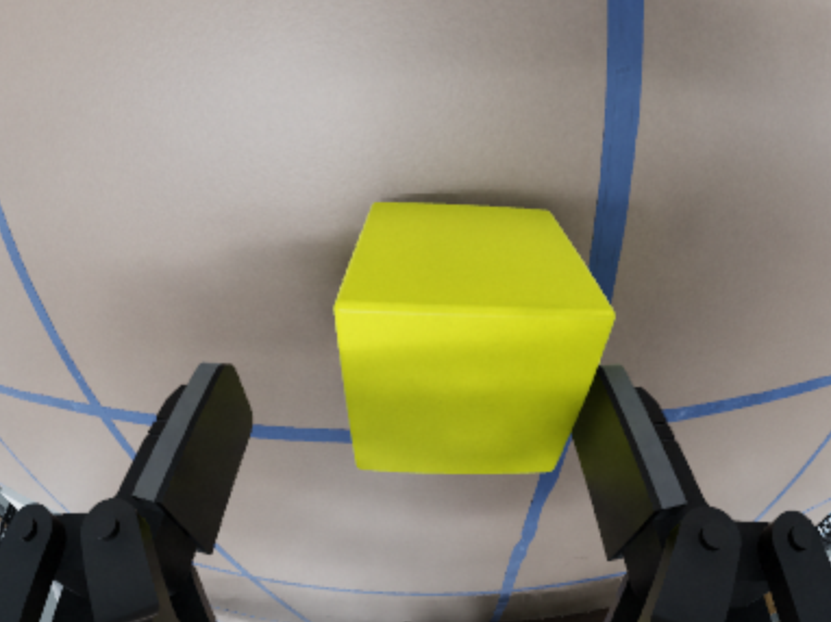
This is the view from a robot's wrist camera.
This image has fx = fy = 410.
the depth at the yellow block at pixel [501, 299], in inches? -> The yellow block at pixel [501, 299] sits 2.7in from the camera.
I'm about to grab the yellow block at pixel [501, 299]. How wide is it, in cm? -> Side to side, the width of the yellow block at pixel [501, 299] is about 4.8cm.
